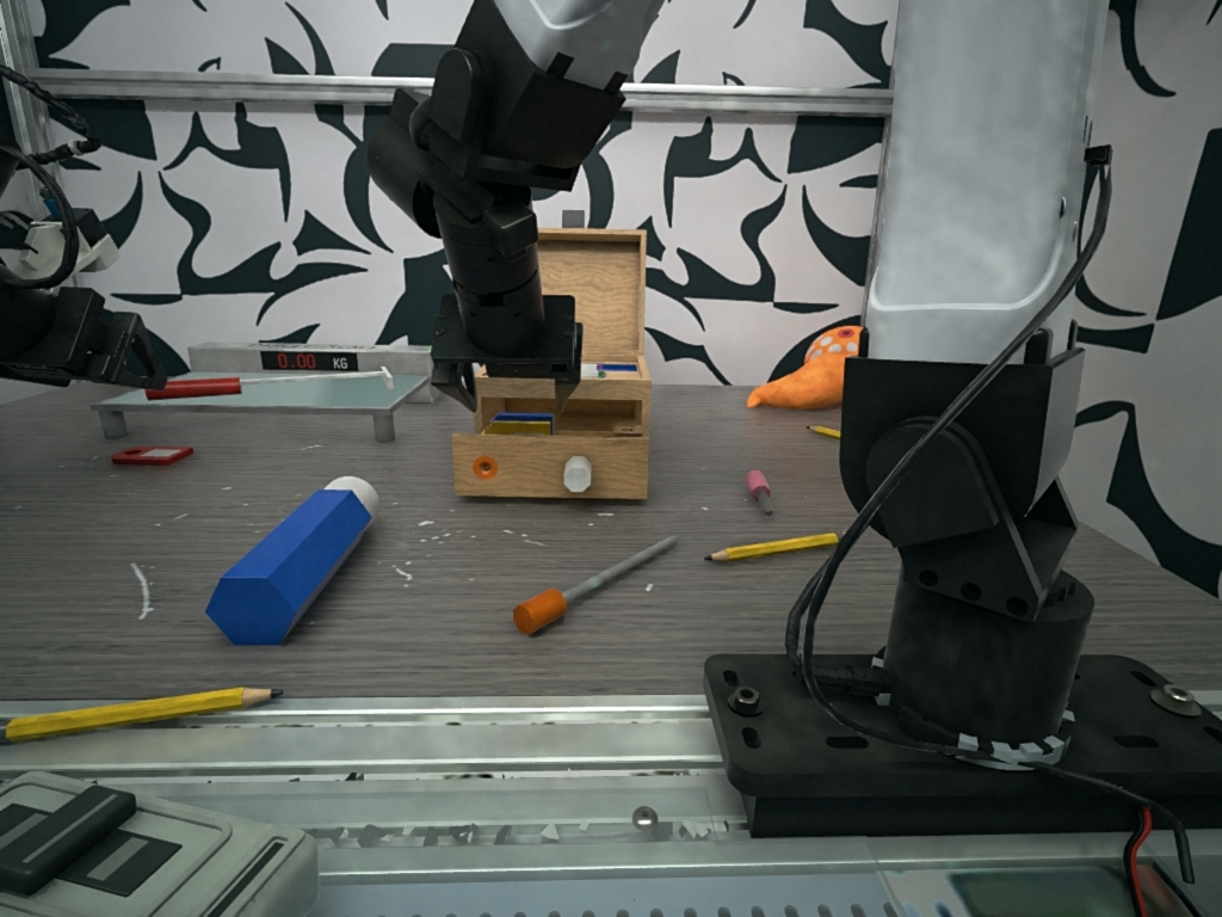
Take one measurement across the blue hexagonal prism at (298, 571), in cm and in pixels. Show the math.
Real span ≈ 4.5 cm
Endpoints: (260, 542), (322, 590)
Span in the image = √((322 − 260)² + (590 − 542)²) = 78 px
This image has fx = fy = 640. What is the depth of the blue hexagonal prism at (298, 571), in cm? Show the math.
Depth = focal length × real span ÷ span in the image = 640 × 4.5 ÷ 78 = 36.9 cm
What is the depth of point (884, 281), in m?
0.216
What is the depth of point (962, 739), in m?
0.226
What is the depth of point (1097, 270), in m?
0.577
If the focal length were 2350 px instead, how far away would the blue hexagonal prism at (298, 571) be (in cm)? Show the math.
Depth = focal length × real span ÷ span in the image = 2350 × 4.5 ÷ 78 = 135.6 cm
